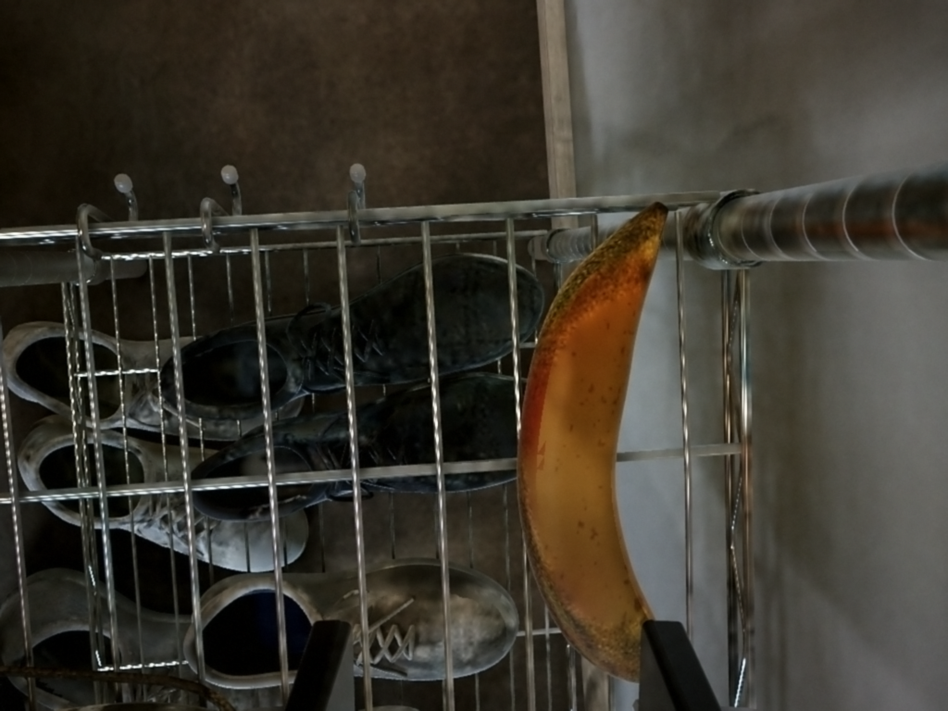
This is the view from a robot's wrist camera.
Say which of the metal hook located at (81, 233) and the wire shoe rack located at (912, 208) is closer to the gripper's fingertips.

wire shoe rack

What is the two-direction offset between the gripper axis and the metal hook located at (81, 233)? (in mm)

left by 138, up by 70

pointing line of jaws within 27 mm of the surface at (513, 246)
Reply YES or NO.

NO

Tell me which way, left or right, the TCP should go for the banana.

right

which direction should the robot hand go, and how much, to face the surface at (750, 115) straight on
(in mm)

right by 118, up by 117

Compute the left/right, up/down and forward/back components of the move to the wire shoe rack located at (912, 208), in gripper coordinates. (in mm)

right by 91, up by 81, forward by 46

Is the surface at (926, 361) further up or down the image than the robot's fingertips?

up

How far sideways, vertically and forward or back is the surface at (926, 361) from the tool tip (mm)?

right by 137, up by 32, forward by 130

